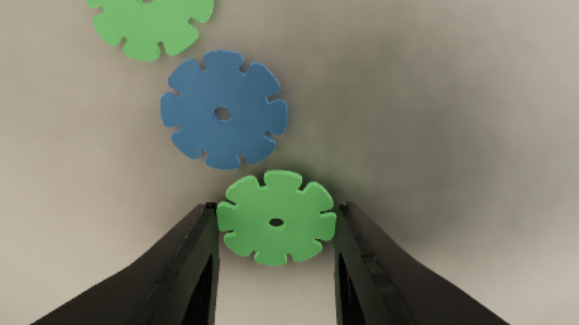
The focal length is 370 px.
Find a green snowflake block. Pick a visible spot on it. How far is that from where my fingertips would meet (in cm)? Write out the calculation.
Where the fingertips would meet: at (276, 221), depth ≈ 10.0 cm
Green snowflake block: at (247, 239), depth ≈ 10.2 cm
Forward = object depth − fingertip depth = 10.2 − 10.0 = 0.2 cm
Right of the fingertips ≈ -0.8 cm
Down from the fingertips ≈ 0.6 cm
Distance = √(forward² + right² + down²) = √(0.2² + (-0.8)² + 0.6²) = 1.0 cm
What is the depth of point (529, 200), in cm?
10.5
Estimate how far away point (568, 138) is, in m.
0.094
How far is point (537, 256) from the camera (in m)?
0.118
